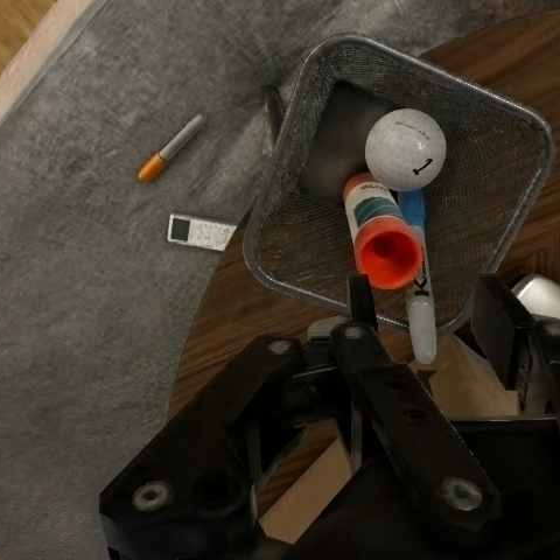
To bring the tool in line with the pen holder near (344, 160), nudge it left.
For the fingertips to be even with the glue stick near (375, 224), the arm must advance 0.04 m.
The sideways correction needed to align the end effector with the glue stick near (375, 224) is 0.01 m to the left.
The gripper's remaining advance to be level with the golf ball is 0.10 m.
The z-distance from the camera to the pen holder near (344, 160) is 0.29 m.
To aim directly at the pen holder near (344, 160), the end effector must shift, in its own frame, up.
